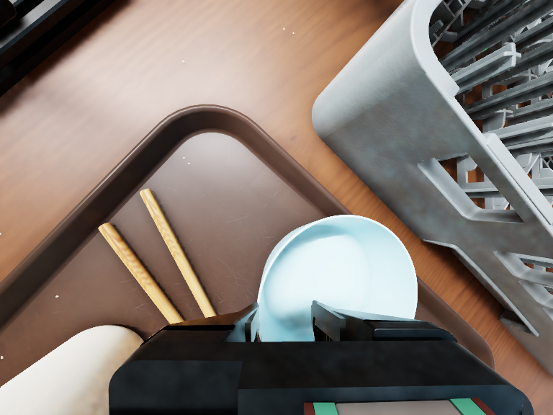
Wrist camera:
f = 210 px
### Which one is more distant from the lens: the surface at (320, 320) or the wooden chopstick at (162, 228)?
wooden chopstick at (162, 228)

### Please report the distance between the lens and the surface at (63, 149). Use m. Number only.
0.146

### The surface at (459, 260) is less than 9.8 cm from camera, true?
nope

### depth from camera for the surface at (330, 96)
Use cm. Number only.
15.8

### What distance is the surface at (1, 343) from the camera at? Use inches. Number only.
5.4

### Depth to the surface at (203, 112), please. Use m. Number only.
0.151

